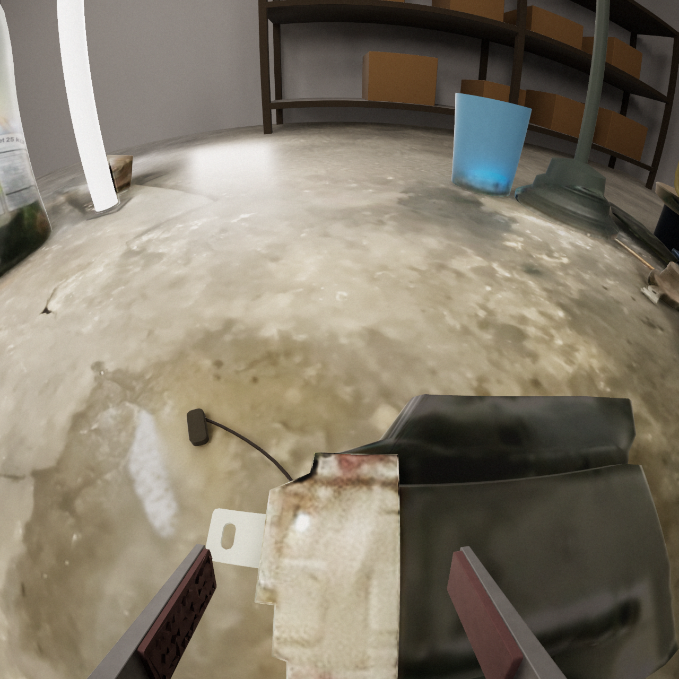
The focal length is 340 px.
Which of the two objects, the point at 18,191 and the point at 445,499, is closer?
the point at 445,499

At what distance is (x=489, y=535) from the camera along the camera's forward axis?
0.128 meters

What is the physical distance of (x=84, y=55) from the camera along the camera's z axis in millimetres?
495

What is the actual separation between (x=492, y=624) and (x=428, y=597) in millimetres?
57

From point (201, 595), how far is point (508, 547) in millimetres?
130

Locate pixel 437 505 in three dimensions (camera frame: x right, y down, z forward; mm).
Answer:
(45, 76, 140)

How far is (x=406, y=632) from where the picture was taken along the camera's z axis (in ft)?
0.326

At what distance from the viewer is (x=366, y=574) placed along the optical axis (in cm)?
11.5

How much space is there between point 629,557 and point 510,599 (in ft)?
0.261

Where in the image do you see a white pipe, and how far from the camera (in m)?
(86, 148), 0.665 m

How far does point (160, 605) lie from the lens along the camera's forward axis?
0.215ft

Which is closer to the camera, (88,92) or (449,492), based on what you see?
(449,492)

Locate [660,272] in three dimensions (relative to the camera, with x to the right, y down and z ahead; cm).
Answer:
(73.7, -15.3, 52.8)

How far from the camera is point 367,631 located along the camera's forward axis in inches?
3.84

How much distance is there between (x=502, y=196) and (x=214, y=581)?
1053 mm

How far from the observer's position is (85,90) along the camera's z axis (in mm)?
562

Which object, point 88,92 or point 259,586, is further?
point 88,92

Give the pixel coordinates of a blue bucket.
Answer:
(498,144)

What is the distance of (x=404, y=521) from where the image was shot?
13.5 centimetres
